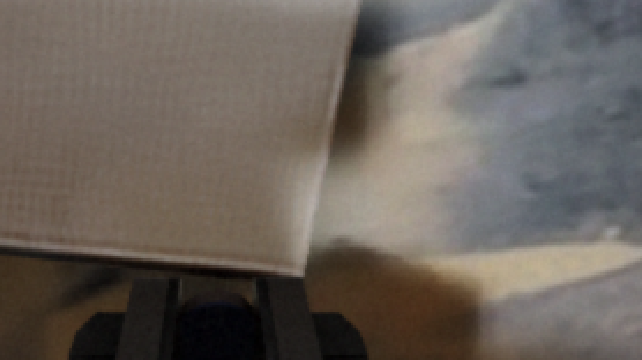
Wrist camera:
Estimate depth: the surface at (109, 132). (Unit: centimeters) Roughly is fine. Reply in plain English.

From where the picture was taken, the surface at (109, 132) is about 14 centimeters away.

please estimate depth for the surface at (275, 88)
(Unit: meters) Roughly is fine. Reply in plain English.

The range from the camera to the surface at (275, 88) is 0.14 meters.

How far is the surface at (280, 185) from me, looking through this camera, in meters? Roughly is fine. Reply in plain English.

Measured from the camera, the surface at (280, 185) is 0.15 meters away.

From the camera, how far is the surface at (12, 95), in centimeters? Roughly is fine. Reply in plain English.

The estimated depth of the surface at (12, 95) from the camera is 13 centimeters.

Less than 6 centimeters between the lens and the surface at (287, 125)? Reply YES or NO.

NO.

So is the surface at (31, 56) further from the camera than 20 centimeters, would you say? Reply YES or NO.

NO.

